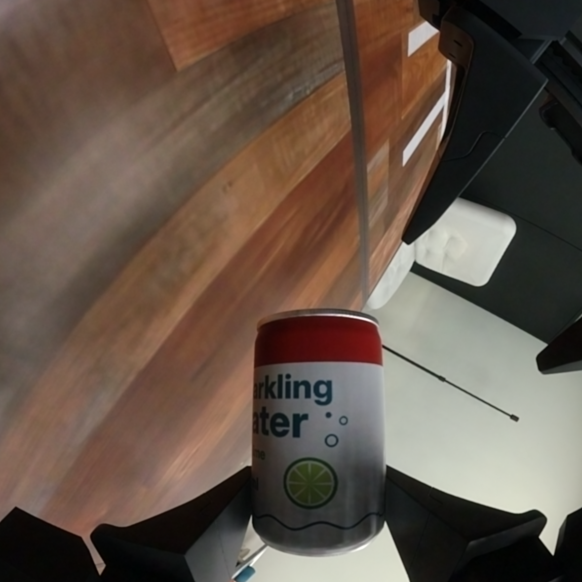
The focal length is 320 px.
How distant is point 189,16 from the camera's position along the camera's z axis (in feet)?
0.274

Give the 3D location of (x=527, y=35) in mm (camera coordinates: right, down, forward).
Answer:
(53, -58, 41)

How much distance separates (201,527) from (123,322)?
0.096 m

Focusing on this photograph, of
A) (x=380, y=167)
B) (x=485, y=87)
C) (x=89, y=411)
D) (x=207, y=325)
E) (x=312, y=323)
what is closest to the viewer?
(x=485, y=87)

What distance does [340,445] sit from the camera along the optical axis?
93 mm

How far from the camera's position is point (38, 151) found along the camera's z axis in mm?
71

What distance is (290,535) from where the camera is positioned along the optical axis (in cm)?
8.3

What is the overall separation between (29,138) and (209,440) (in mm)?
259

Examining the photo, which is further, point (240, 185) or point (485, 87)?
point (240, 185)

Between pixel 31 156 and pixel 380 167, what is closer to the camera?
pixel 31 156

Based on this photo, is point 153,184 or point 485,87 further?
point 153,184

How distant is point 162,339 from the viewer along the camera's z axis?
0.158 meters

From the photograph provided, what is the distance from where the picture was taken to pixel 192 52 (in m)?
0.095

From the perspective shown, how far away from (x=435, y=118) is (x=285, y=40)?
37.3 cm

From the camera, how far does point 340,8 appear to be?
0.138 meters

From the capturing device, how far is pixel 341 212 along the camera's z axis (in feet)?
0.883

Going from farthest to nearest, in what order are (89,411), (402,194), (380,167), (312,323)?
(402,194), (380,167), (89,411), (312,323)

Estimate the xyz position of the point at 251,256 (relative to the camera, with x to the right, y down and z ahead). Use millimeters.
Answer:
(-24, -21, 192)

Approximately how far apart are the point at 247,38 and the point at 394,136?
229 mm

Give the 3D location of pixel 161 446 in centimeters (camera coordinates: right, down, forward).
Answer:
(-9.3, 11.1, 19.7)

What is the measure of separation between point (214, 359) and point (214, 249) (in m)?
0.082

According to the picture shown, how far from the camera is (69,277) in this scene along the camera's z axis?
0.100 metres

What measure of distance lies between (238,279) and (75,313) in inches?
3.97
